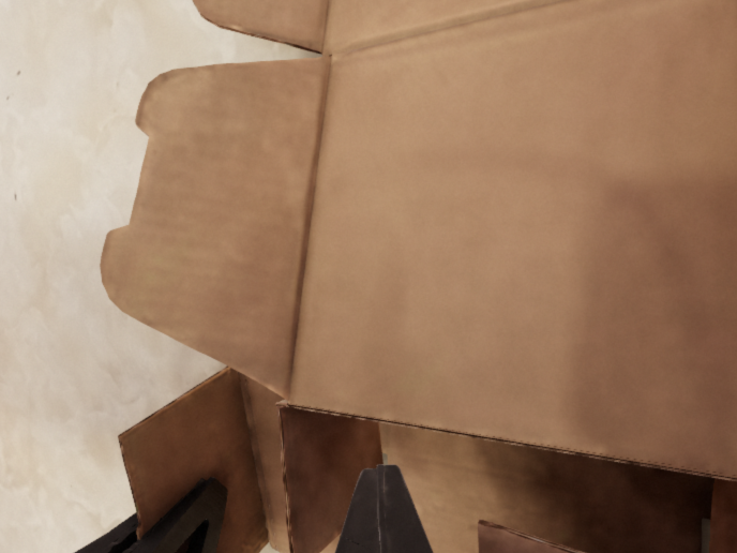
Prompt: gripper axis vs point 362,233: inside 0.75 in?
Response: no

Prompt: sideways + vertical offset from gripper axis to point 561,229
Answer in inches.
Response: right 1.6 in and up 2.1 in

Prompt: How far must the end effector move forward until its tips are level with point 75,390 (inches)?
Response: ~5.8 in

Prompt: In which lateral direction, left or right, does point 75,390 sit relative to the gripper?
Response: left

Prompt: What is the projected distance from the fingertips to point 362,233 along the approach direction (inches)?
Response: ~1.6 in

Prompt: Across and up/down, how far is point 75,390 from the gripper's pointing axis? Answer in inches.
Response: left 7.2 in and down 4.1 in

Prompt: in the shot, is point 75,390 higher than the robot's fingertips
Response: yes

